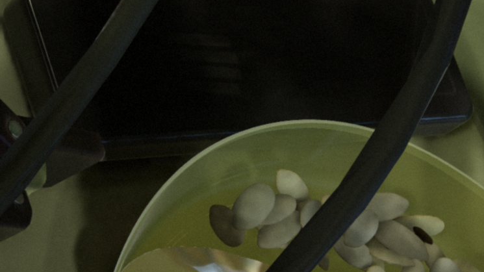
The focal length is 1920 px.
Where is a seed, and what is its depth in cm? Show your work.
Pixel: (389, 256)
Edge pixels: (369, 249), (415, 265)
Span in pixels = sqrt((415 - 369)**2 + (265 - 249)**2) = 49 px
Real span ~ 1.6 cm
Distance = focal length * real span / span in pixels = 1920 * 1.6 / 49 = 62.7 cm
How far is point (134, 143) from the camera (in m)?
0.547
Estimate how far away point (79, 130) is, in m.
0.486
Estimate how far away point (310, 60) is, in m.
0.596
